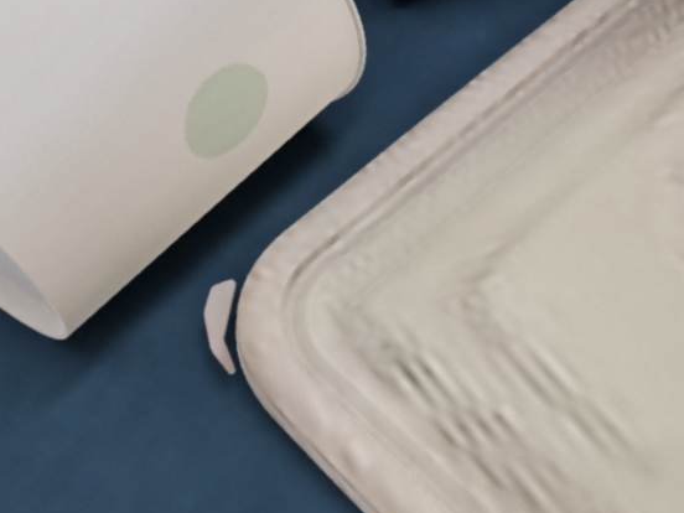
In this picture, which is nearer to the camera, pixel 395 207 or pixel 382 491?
pixel 382 491

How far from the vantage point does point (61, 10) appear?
0.151m

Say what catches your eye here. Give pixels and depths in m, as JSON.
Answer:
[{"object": "white paper cup", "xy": [148, 118], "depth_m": 0.152}]

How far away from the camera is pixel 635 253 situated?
17.9 cm

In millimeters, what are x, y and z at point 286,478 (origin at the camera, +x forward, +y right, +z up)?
(159, -10, -41)

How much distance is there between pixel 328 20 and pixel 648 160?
7.5cm

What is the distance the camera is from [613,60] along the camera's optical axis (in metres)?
0.209

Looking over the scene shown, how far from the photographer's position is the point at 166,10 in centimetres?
15.5

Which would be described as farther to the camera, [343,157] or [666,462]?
[343,157]

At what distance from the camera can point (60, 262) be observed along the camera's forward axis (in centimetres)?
14.7

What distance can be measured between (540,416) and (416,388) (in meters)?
0.023

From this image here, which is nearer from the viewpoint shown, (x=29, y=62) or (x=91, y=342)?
(x=29, y=62)

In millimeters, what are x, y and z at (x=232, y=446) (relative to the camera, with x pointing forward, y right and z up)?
(163, -21, -36)

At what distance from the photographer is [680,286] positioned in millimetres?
174

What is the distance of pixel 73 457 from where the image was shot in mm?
163

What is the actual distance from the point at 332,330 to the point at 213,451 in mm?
33

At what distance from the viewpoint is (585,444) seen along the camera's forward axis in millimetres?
156

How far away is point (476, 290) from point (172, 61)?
0.240ft
